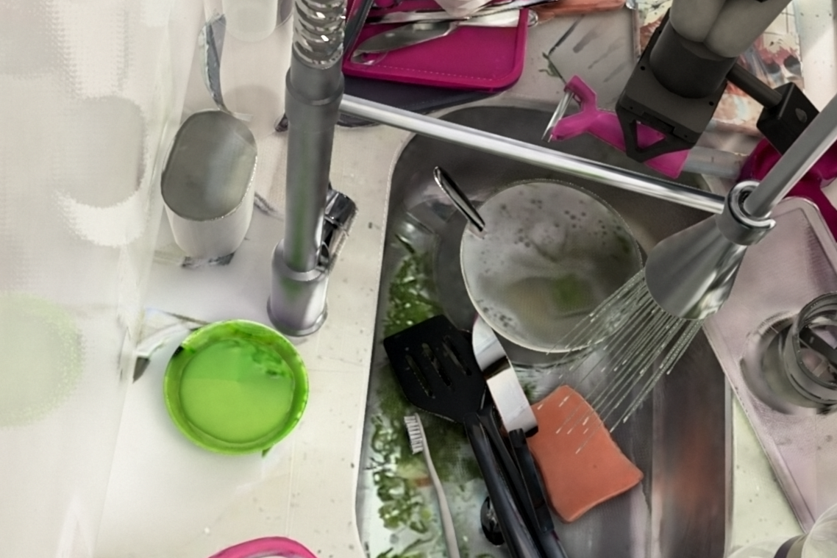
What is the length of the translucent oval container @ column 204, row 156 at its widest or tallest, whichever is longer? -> 115 mm.
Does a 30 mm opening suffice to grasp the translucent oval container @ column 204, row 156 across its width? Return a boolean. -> False
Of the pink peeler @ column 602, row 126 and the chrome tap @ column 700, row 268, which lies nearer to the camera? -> The chrome tap.
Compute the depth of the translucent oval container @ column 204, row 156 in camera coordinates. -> 860 mm.
